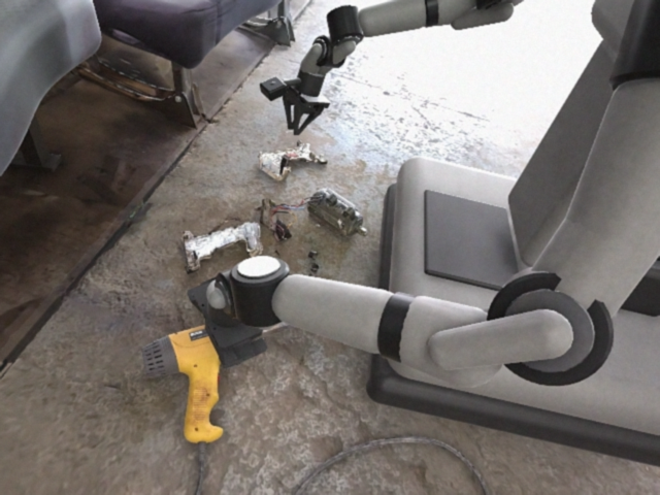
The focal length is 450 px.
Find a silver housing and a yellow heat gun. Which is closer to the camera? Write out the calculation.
Silver housing: pixel (218, 238), depth ≈ 88.5 cm
Yellow heat gun: pixel (199, 363), depth ≈ 67.3 cm
Compare the depths: 67.3 < 88.5
Answer: yellow heat gun
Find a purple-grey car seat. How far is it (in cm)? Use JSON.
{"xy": [176, 20], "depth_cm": 90.0}
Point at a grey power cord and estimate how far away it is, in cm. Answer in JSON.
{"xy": [375, 443], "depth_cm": 67.2}
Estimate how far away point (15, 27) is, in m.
0.64
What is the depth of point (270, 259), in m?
0.50
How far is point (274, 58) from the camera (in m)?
1.49
